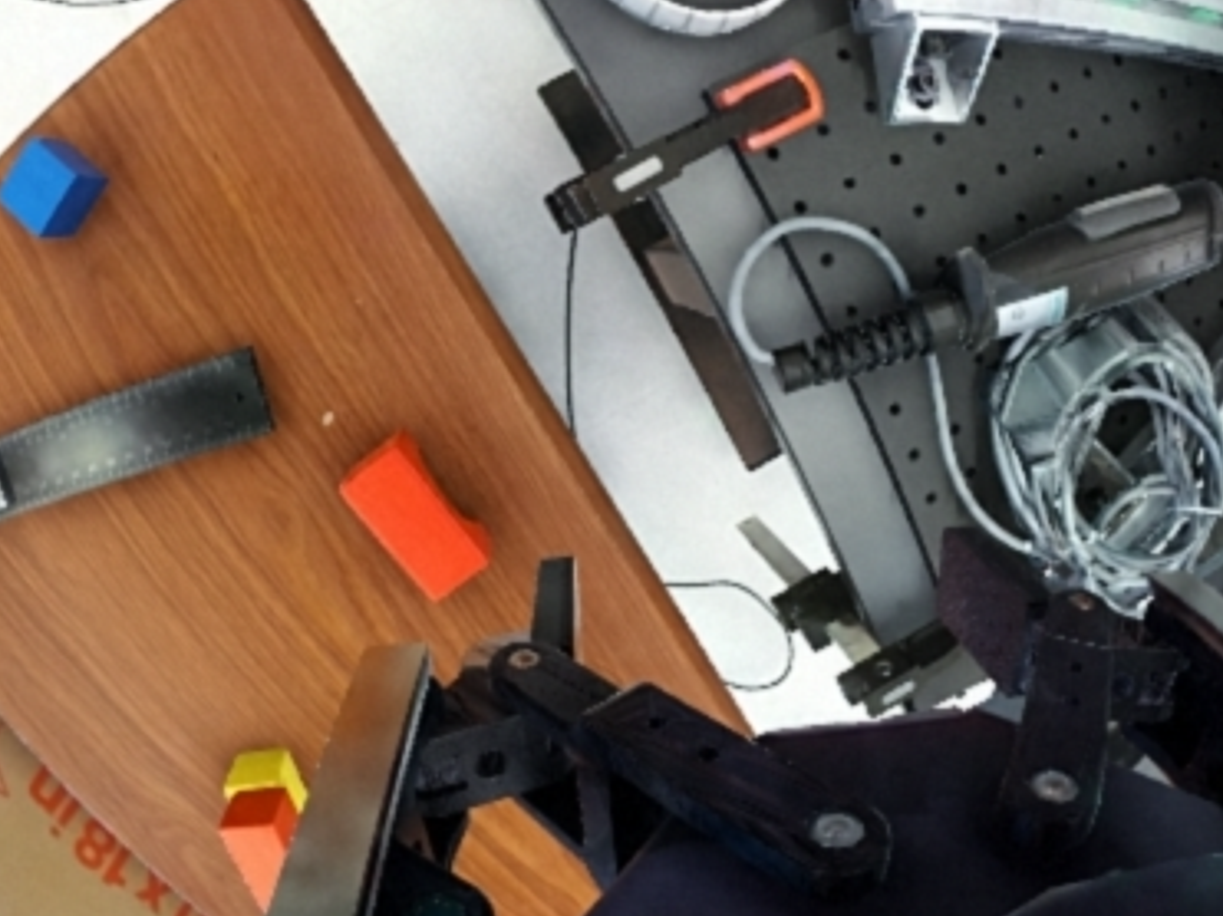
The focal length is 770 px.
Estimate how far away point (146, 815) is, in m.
0.349
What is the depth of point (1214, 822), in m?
0.070
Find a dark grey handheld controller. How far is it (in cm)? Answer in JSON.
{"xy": [1049, 288], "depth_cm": 28.7}
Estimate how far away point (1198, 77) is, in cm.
28.9
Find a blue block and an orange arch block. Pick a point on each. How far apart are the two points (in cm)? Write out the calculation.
Blue block: at (54, 202), depth ~ 21.2 cm
Orange arch block: at (384, 489), depth ~ 27.8 cm
Gap in the image plane ~ 16.4 cm
Depth gap = 27.8 - 21.2 = 6.6 cm
Total distance = sqrt(gap in the image plane**2 + depth gap**2) = sqrt(16.4**2 + 6.6**2) = 17.7 cm
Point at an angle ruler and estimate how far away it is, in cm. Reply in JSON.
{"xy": [173, 420], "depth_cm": 27.1}
